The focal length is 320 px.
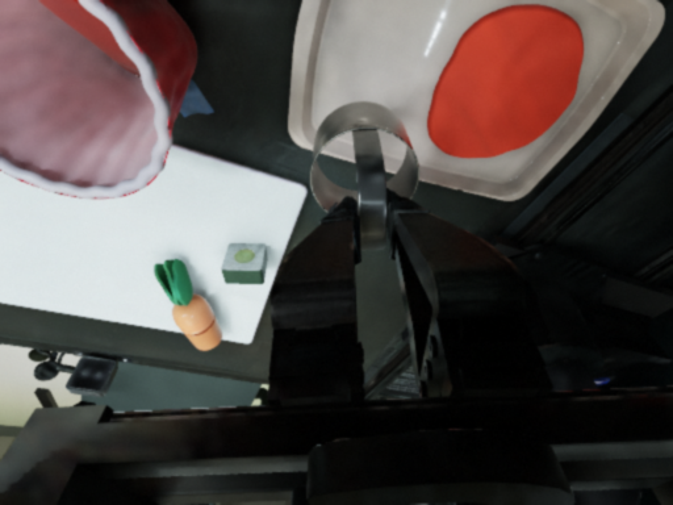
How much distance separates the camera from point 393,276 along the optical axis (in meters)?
0.373

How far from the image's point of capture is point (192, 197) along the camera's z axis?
28.5 centimetres

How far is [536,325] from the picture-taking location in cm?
29.9

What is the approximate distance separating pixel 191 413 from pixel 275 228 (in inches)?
9.96

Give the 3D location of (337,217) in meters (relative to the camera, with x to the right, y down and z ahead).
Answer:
(0.000, -0.013, 0.119)

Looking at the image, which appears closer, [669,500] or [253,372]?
[669,500]

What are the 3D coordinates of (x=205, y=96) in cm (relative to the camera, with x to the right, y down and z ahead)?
(-9.5, -11.3, 23.2)

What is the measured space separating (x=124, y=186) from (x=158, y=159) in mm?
26

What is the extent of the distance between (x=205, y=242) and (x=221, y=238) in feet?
0.058

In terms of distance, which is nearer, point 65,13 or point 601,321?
point 65,13

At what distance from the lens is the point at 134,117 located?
7.99 inches

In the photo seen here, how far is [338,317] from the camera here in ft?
0.242

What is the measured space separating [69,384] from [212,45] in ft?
1.574

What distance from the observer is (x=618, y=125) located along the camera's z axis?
0.254 meters

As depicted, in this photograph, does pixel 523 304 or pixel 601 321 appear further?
pixel 601 321

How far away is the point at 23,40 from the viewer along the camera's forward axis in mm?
161

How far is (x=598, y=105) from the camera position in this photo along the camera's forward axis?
0.233m
